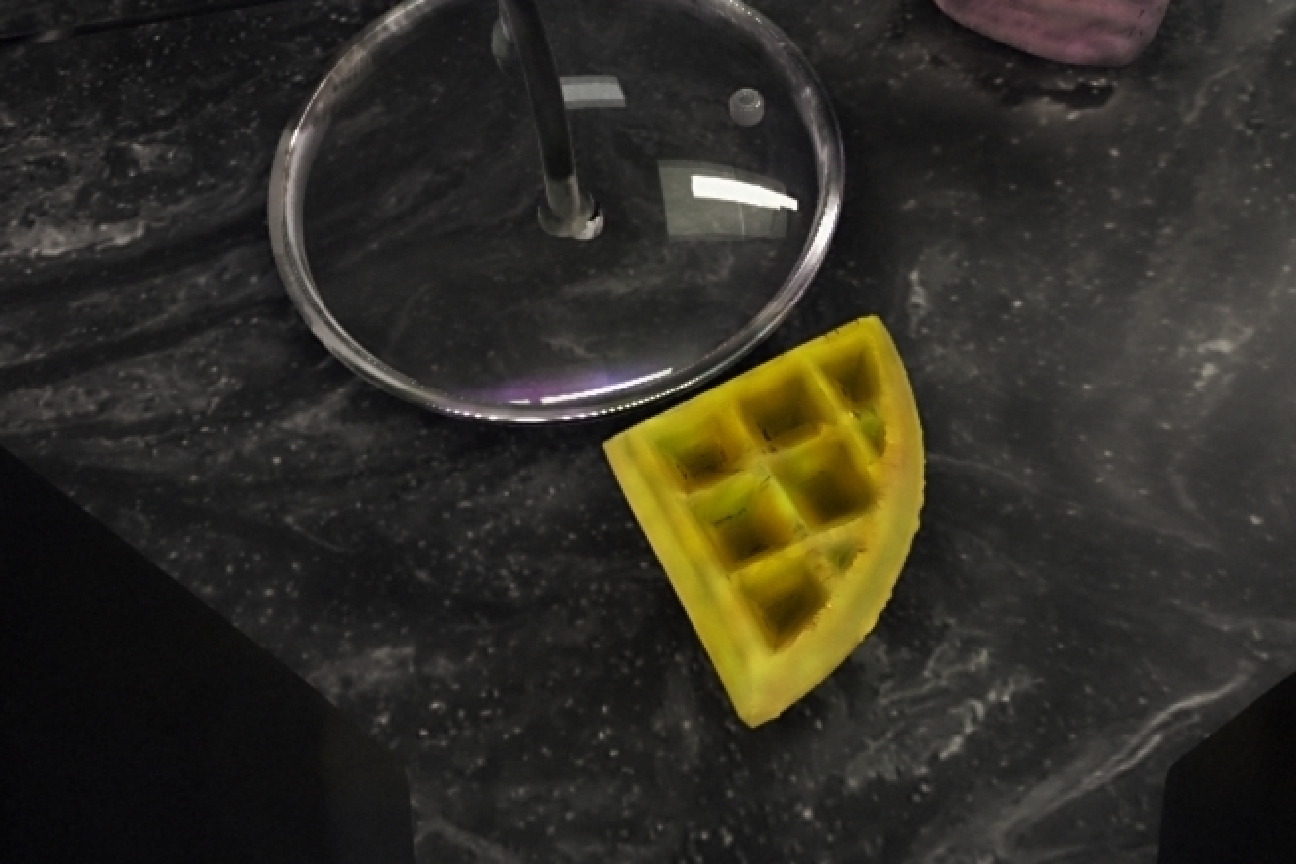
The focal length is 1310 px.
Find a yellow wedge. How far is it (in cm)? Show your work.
Location: (796, 518)
Endpoints: (737, 375), (866, 633)
Size in the image = √((866 − 737)² + (633 − 375)²) = 288 px
Actual size ≈ 7.1 cm
Depth = focal length × actual size / size in the image = 1310 × 7.1 / 288 = 32.3 cm
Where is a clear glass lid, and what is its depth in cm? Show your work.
Location: (535, 163)
Endpoints: (271, 238), (842, 143)
Size in the image = √((842 − 271)² + (238 − 143)²) = 579 px
Actual size ≈ 16.8 cm
Depth = focal length × actual size / size in the image = 1310 × 16.8 / 579 = 38.0 cm
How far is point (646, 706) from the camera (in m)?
0.329
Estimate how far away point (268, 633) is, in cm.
33.8
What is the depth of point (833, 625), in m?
0.304
